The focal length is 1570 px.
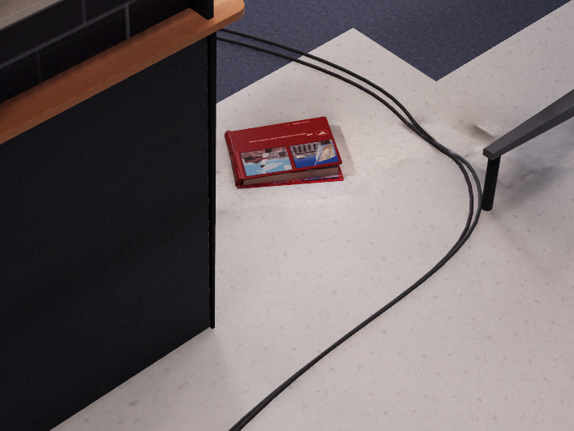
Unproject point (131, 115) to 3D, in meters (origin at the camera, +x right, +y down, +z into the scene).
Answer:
(-0.179, -0.115, 1.813)

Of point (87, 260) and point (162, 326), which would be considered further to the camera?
point (162, 326)

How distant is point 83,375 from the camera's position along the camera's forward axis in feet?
6.640

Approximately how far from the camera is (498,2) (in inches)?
108.85

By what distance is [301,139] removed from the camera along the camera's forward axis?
8.026ft

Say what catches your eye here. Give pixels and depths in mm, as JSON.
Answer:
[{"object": "red book", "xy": [311, 160], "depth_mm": 2410}]

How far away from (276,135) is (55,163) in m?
0.736

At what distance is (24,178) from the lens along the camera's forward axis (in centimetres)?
174.1

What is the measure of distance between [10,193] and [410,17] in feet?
3.814

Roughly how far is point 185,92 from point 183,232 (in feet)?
0.743

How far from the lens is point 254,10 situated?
107.47 inches

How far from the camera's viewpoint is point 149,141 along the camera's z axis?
186.2 cm

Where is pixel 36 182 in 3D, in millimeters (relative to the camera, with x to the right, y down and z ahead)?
(-280, -37, 1759)

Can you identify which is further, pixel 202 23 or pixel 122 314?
pixel 122 314

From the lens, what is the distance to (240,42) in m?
2.652

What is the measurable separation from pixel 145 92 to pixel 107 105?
56 mm

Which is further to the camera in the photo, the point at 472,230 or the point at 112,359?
the point at 472,230

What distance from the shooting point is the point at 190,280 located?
2081 millimetres
